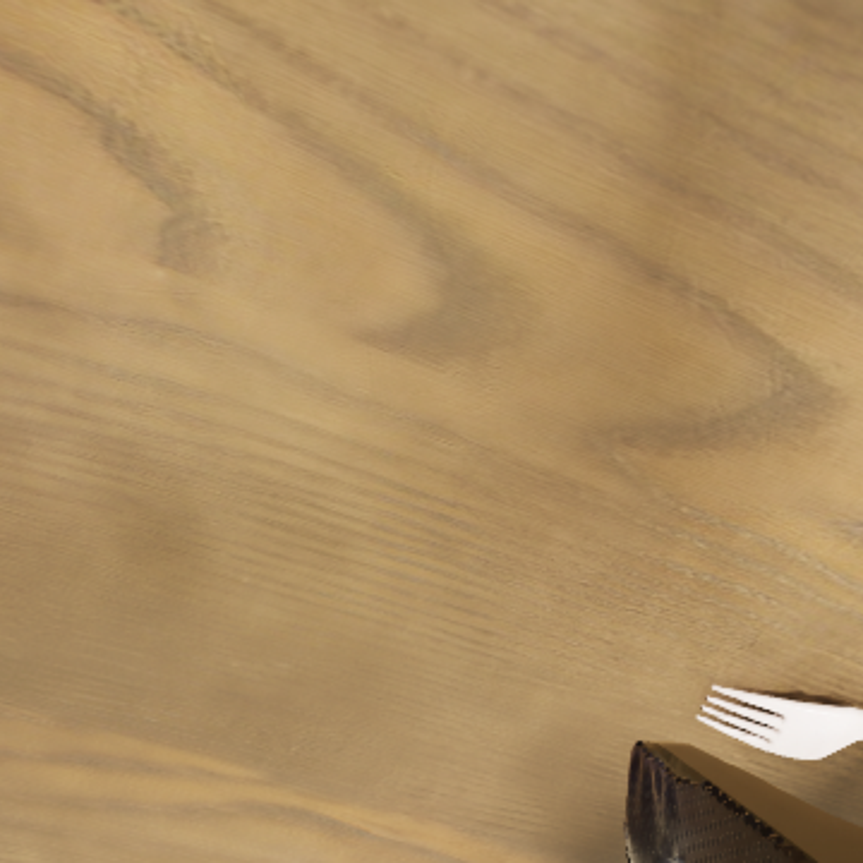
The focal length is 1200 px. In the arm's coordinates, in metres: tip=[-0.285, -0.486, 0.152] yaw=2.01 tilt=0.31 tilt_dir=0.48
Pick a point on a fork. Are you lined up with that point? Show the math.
Fork: at (804, 720)
Where the gripper would land: (293, 172)
Offset right in the image: about 0.164 m
Offset up in the image: about -0.192 m
Image right, in the arm's axes = (cos(yaw), sin(yaw)) = (cos(2.01), sin(2.01)) = (-0.425, 0.905)
Image up, in the arm's axes = (-sin(yaw), cos(yaw)) = (-0.905, -0.425)
Move = offset right * image right + offset up * image up = 0.164 * (-0.425, 0.905) + (-0.192) * (-0.905, -0.425) = (0.104, 0.230) m
New position = tip + move = (-0.285, -0.486) + (0.104, 0.230) = (-0.181, -0.256) m
Distance to move = sqrt(0.104^2 + 0.230^2) = 0.252 m
Lined up (within 0.02 m)? 0.252 >= 0.02, so no
